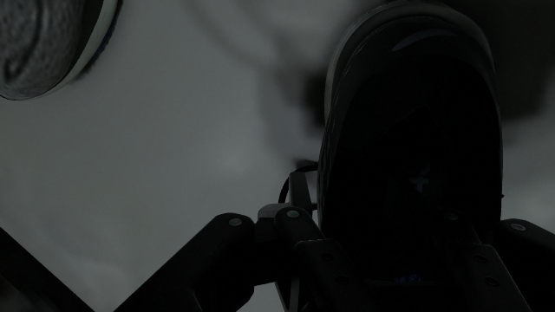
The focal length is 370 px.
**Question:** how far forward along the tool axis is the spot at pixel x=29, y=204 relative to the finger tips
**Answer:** 0.135 m

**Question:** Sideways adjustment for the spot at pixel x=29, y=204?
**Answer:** left: 0.245 m

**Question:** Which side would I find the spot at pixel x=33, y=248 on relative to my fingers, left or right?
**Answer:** left

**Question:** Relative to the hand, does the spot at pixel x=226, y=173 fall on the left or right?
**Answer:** left

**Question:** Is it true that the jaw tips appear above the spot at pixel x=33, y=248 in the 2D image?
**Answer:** yes

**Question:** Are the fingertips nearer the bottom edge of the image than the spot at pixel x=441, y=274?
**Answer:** no

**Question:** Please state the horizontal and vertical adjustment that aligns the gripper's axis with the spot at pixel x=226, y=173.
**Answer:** left: 0.066 m, then down: 0.027 m

